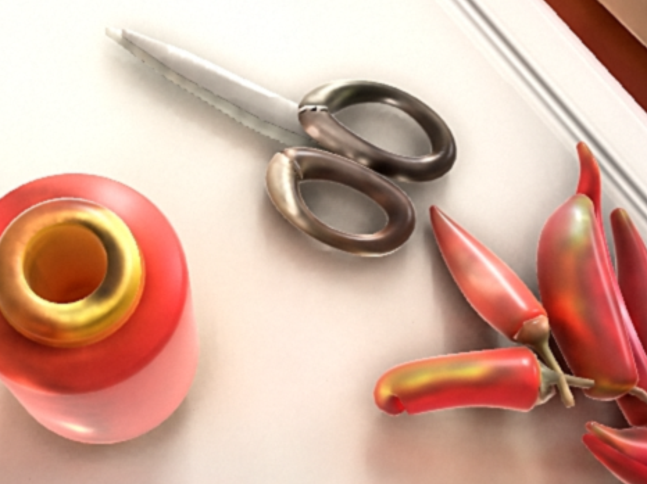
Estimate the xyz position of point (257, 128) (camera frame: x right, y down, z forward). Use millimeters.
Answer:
(-25, -41, 307)

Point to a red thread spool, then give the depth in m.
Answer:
(115, 325), 0.187 m

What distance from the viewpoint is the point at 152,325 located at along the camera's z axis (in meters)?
0.191

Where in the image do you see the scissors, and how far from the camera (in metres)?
[318, 133], 0.305 metres

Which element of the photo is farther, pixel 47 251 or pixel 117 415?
pixel 117 415

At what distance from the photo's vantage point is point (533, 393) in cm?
26.4

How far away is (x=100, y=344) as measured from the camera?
186 millimetres

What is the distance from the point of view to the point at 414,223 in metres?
0.302

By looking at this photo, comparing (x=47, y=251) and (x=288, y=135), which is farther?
(x=288, y=135)

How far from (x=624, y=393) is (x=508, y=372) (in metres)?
0.039

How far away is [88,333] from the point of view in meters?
0.181

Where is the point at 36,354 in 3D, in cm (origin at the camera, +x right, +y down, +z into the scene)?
(-6.6, 2.6, 18.3)

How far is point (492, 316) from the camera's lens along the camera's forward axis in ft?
0.927

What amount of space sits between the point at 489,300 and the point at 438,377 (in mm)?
34

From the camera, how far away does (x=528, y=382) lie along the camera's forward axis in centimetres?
26.3

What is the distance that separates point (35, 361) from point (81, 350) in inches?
0.43

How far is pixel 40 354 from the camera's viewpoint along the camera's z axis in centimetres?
18.3

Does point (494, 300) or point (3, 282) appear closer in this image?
point (3, 282)
